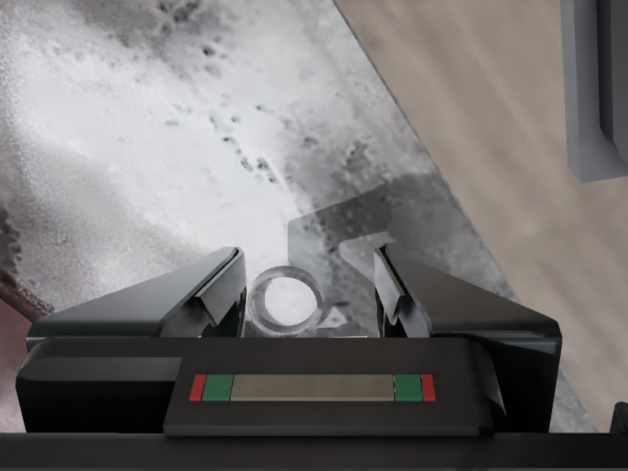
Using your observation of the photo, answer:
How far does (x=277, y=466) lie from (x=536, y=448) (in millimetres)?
33

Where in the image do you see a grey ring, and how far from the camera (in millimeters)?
(266, 277), 227 millimeters

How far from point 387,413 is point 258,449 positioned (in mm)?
17

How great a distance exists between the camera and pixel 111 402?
4.91 inches

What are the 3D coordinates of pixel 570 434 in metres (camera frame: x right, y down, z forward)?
(0.033, 0.026, 0.107)

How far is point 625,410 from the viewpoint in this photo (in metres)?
0.110

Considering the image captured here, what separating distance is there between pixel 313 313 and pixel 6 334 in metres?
0.086

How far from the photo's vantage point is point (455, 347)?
0.397ft

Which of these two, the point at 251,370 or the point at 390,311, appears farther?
the point at 390,311

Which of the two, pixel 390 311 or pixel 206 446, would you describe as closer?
pixel 206 446

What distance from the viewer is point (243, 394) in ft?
0.367

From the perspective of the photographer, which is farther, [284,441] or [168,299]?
[168,299]

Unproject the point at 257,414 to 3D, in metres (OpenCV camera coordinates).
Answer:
(-0.007, 0.024, 0.109)

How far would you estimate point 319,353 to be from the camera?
0.120 meters

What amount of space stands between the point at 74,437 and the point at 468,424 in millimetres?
51

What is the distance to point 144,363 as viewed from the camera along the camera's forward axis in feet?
0.397

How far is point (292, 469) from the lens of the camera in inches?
4.04

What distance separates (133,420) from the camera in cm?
12.6
